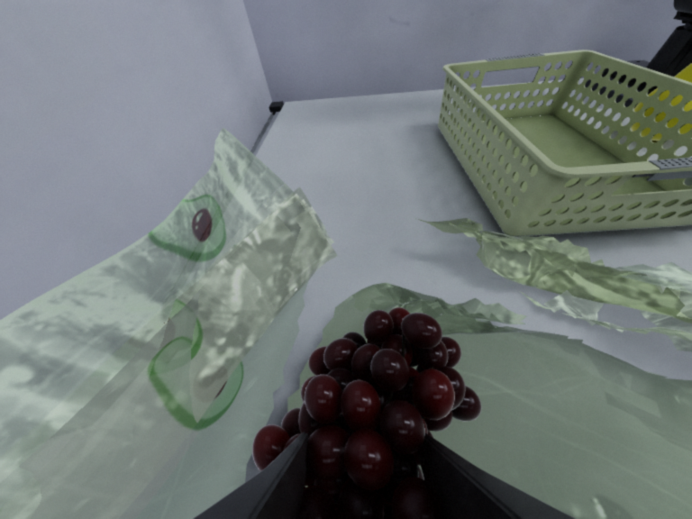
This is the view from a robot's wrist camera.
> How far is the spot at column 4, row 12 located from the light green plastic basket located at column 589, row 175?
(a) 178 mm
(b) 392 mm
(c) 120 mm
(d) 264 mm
b
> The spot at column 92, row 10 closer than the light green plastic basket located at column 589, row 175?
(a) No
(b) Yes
a
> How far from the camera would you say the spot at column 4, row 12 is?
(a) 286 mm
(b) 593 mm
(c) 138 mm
c
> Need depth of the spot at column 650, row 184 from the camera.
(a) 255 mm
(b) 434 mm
a
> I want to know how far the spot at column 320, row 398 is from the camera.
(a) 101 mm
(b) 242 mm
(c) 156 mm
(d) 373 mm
a
